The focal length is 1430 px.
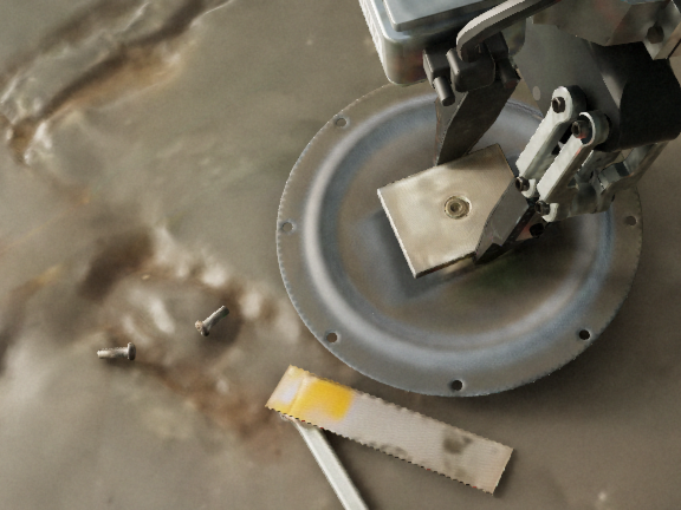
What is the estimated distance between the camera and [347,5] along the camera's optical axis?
0.667 metres

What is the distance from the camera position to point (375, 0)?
1.301 feet

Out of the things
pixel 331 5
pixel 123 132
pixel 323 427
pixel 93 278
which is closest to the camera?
pixel 323 427

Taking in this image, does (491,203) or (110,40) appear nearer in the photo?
(491,203)

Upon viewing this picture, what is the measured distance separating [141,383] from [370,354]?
0.091 m

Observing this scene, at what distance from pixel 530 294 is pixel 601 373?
0.041m

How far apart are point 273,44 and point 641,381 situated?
0.775 feet

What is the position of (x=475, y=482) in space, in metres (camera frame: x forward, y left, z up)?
(0.507, -0.048, -0.081)

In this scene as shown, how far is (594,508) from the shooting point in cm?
50.0

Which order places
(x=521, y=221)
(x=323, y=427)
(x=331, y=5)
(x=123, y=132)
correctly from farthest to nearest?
(x=331, y=5) → (x=123, y=132) → (x=323, y=427) → (x=521, y=221)

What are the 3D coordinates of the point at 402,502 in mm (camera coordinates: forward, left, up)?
(508, -22, -88)

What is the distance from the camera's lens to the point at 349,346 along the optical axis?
527 millimetres

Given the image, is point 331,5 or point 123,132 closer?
point 123,132

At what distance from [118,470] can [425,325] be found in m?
0.124

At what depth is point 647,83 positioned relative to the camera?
42.1 cm

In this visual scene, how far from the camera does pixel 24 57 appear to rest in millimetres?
656

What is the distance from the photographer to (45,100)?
2.090 feet

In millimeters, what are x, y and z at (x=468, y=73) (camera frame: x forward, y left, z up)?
(387, -35, 49)

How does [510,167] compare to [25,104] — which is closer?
[510,167]

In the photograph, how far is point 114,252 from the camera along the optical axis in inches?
23.26

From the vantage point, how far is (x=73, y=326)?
572mm

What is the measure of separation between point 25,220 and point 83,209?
0.95 inches

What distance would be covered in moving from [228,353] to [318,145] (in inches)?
3.51
